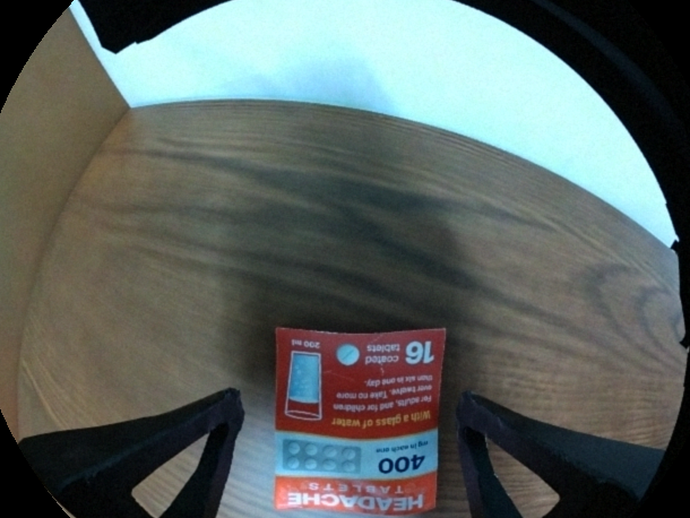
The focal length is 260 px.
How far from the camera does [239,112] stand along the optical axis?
19.5 centimetres

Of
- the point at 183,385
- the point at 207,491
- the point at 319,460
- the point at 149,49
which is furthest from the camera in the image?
the point at 149,49

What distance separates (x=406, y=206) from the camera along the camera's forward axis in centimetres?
15.8

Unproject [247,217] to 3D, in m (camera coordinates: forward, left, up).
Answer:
(0.157, 0.062, 0.026)

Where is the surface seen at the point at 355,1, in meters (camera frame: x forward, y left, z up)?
(0.105, -0.005, 0.157)

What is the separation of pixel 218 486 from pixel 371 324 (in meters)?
0.104

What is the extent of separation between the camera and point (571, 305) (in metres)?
0.133

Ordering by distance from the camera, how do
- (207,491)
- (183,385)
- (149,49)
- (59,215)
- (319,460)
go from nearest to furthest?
1. (207,491)
2. (319,460)
3. (183,385)
4. (149,49)
5. (59,215)

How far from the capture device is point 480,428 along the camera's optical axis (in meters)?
0.064

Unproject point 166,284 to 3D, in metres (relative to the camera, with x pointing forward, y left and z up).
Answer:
(0.142, 0.115, -0.016)

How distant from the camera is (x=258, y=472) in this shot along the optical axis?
105mm

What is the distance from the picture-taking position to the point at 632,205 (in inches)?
5.73

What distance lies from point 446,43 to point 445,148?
0.080 meters

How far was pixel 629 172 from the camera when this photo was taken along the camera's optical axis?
0.401 ft

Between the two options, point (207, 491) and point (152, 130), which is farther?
point (152, 130)

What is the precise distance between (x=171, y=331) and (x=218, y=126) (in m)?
0.170

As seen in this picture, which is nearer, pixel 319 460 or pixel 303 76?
pixel 319 460

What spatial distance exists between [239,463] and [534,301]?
20.1 centimetres

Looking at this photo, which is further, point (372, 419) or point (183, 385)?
point (183, 385)

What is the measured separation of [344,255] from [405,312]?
4.6 centimetres

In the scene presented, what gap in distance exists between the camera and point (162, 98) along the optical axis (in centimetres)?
20.9

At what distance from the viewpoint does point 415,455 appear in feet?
0.256

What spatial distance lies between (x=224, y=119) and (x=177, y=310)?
6.51 inches
